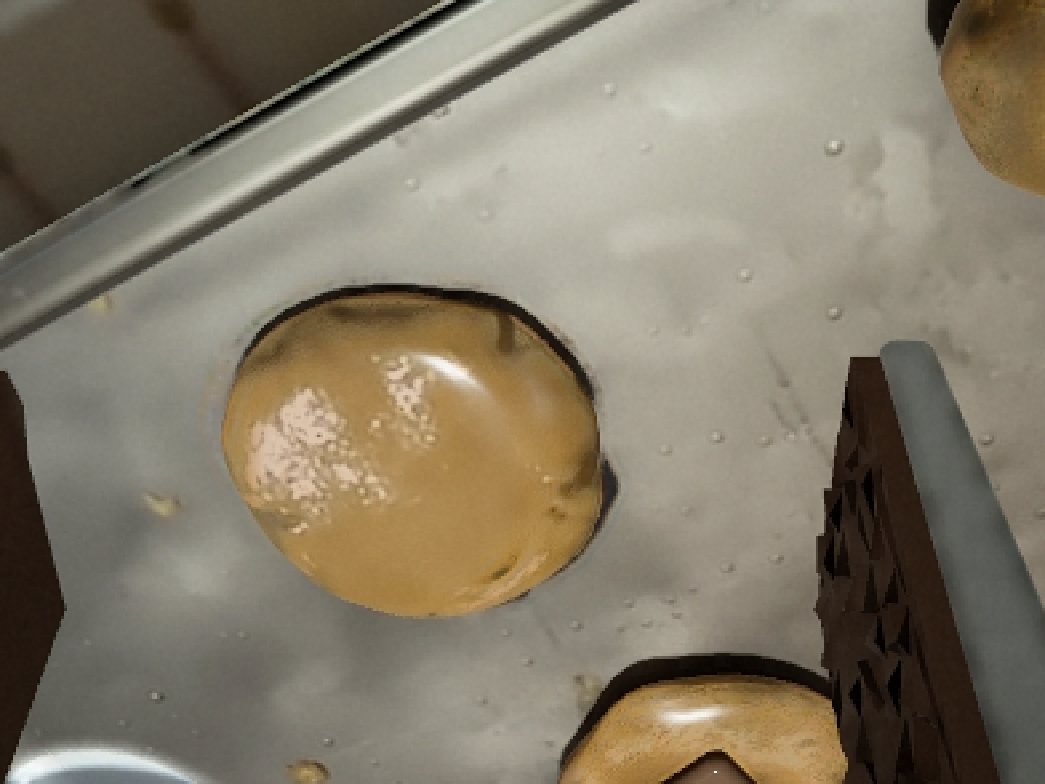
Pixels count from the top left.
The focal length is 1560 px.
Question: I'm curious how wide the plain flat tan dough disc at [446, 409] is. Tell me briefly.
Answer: Best guess: 61 mm.

